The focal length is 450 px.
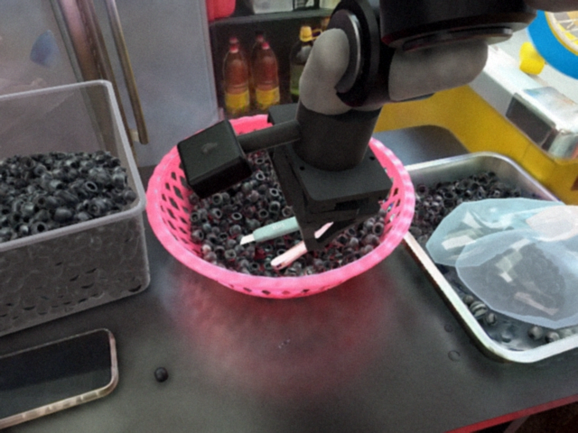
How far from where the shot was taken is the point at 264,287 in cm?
42.2

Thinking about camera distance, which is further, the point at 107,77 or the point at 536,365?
the point at 107,77

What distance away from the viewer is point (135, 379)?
46.2 cm

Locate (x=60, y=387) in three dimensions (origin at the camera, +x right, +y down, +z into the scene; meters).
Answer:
(-0.224, 0.168, 0.442)

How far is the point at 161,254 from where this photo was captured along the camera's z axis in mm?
583

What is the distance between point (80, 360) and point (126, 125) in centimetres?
66.6

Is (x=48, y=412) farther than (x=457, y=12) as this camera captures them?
Yes

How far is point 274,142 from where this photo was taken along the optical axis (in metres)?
0.31

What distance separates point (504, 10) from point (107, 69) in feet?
2.91

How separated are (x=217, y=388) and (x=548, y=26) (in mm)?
648

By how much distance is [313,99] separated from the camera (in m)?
0.28

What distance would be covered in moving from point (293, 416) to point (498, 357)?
0.707 ft

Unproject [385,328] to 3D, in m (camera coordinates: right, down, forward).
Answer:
(0.108, 0.126, 0.506)

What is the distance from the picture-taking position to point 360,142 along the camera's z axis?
307 millimetres

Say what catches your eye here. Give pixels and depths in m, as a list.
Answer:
- pink basket (174, 246): 0.456 m
- phone (66, 364): 0.460 m
- translucent plastic bag (512, 280): 0.483 m

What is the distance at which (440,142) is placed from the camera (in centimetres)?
76.9

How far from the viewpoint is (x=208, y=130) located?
0.31 metres

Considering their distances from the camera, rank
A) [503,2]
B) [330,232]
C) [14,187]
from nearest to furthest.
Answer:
[503,2]
[330,232]
[14,187]
